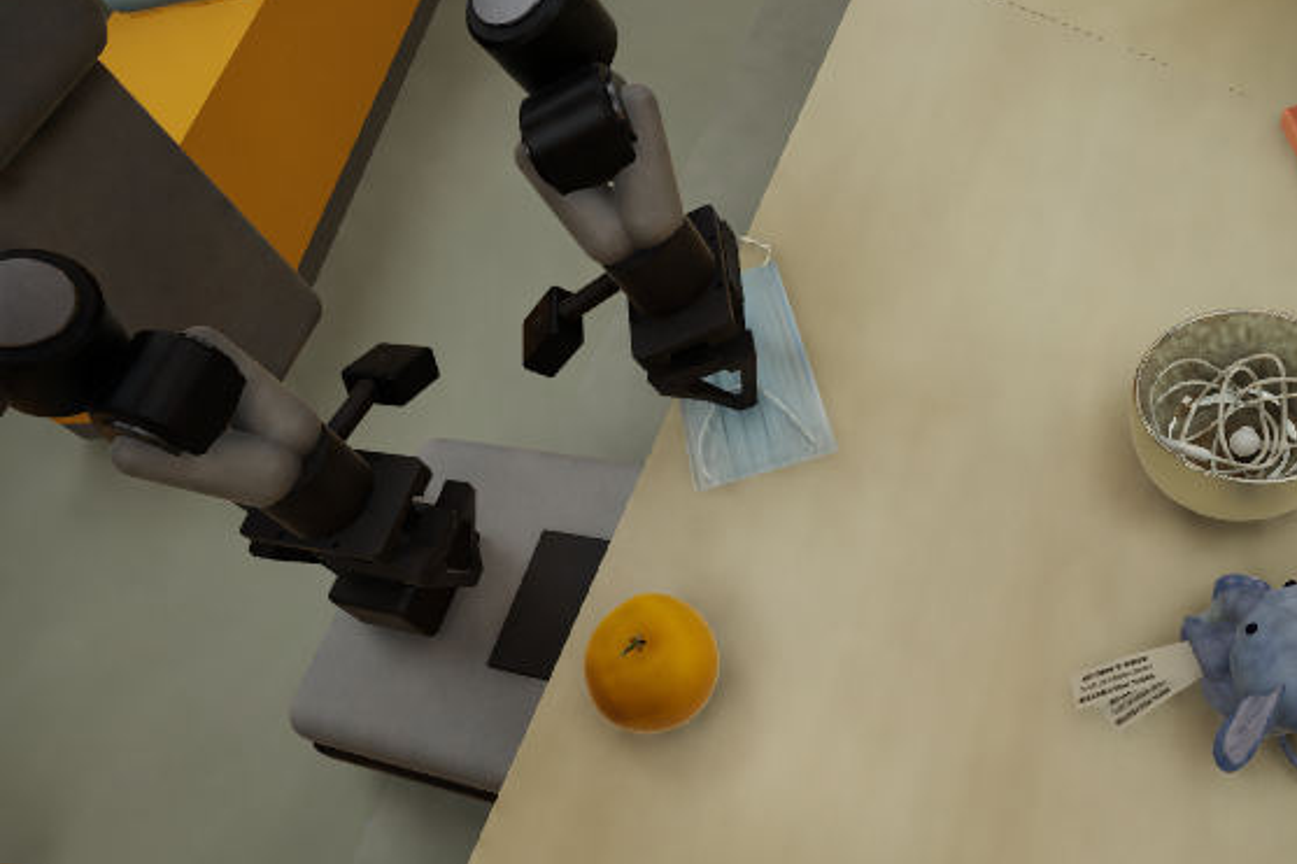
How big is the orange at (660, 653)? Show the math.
Physical size ≈ 7.5 cm
Endpoints: (601, 714), (700, 614)
Size in the image = √((700 - 601)² + (714 - 614)²) = 141 px
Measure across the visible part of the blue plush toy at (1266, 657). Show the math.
Physical size ≈ 7.5 cm
Endpoints: (1254, 754), (1275, 589)
Size in the image = √((1275 - 1254)² + (754 - 589)²) = 166 px
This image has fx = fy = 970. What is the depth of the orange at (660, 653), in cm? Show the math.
Depth = focal length × physical size / size in the image = 970 × 7.5 / 141 = 51.6 cm
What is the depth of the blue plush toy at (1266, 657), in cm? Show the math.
Depth = focal length × physical size / size in the image = 970 × 7.5 / 166 = 43.8 cm
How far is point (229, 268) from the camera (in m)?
0.793
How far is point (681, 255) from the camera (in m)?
0.549
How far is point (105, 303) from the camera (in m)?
0.456
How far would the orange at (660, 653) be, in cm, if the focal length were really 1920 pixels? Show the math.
Depth = focal length × physical size / size in the image = 1920 × 7.5 / 141 = 102.1 cm
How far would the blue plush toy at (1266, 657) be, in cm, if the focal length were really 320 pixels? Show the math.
Depth = focal length × physical size / size in the image = 320 × 7.5 / 166 = 14.5 cm
